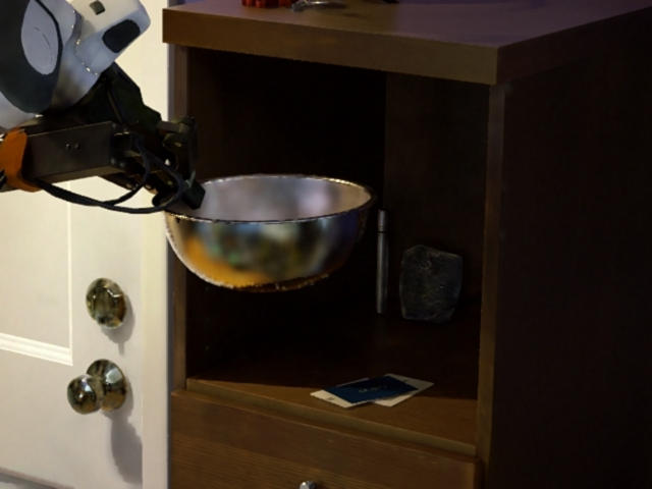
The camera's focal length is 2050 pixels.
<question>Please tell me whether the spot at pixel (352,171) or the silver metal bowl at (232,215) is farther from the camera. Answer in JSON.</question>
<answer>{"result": "spot at pixel (352,171)"}</answer>
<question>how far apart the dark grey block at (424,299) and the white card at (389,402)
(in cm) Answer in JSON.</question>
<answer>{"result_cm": 29}</answer>
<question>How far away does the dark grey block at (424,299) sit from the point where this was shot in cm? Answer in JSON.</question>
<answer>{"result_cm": 229}</answer>
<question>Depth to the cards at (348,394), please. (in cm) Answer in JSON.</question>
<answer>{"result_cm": 203}</answer>
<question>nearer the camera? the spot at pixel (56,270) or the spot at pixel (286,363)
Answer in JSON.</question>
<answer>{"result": "spot at pixel (286,363)"}</answer>
